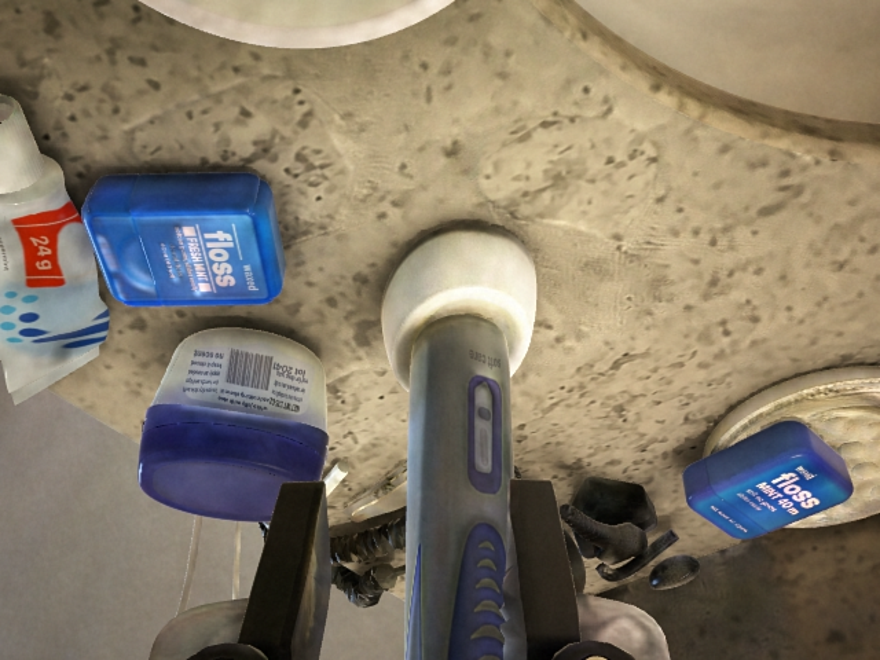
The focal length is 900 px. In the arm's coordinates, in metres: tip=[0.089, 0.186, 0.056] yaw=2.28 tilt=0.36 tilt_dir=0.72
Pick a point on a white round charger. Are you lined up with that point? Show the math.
White round charger: at (484, 255)
Where the gripper would land: (425, 108)
Error right in the image: about 0.016 m
Error up in the image: about -0.039 m
Image right, in the arm's axes = (cos(yaw), sin(yaw)) = (cos(2.28), sin(2.28)) = (-0.651, 0.759)
Image up, in the arm's axes = (-sin(yaw), cos(yaw)) = (-0.759, -0.651)
Move = error right * image right + error up * image up = 0.016 * (-0.651, 0.759) + (-0.039) * (-0.759, -0.651) = (0.019, 0.038) m
Goal = tip + move = (0.089, 0.186) + (0.019, 0.038) = (0.108, 0.224) m
Length of the move = sqrt(0.019^2 + 0.038^2) = 0.042 m
Lined up (within 0.02 m)? 0.042 >= 0.02, so no
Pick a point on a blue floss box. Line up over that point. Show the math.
Blue floss box: at (156, 257)
Where the gripper would land: (425, 108)
Error right in the image: about -0.076 m
Error up in the image: about -0.038 m
Image right, in the arm's axes = (cos(yaw), sin(yaw)) = (cos(2.28), sin(2.28)) = (-0.651, 0.759)
Image up, in the arm's axes = (-sin(yaw), cos(yaw)) = (-0.759, -0.651)
Move = error right * image right + error up * image up = -0.076 * (-0.651, 0.759) + (-0.038) * (-0.759, -0.651) = (0.078, -0.033) m
Goal = tip + move = (0.089, 0.186) + (0.078, -0.033) = (0.167, 0.153) m
Length of the move = sqrt(0.078^2 + (-0.033)^2) = 0.085 m
Lined up before moving (within 0.02 m)? 0.085 >= 0.02, so no
